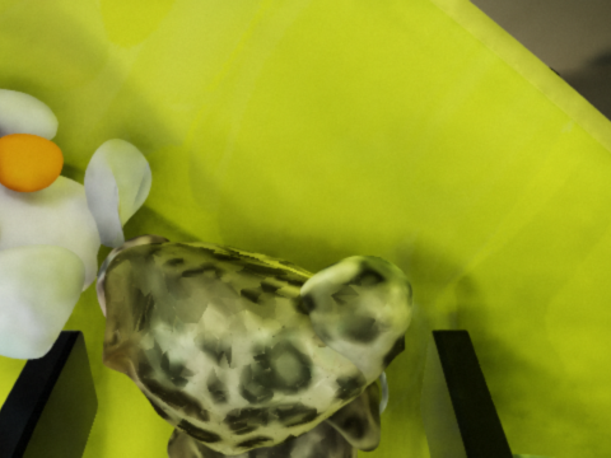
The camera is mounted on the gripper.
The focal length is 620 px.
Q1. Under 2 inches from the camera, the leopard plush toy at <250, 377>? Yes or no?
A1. no

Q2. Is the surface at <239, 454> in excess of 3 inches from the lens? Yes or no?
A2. yes

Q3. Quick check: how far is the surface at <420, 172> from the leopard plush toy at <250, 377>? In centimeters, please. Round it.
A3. About 4 centimeters, straight-line.

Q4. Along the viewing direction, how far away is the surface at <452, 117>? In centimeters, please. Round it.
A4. About 8 centimeters from the camera.

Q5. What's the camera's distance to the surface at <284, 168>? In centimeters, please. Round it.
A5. Close to 11 centimeters.

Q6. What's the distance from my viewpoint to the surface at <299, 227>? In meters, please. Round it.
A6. 0.12 meters, roughly.

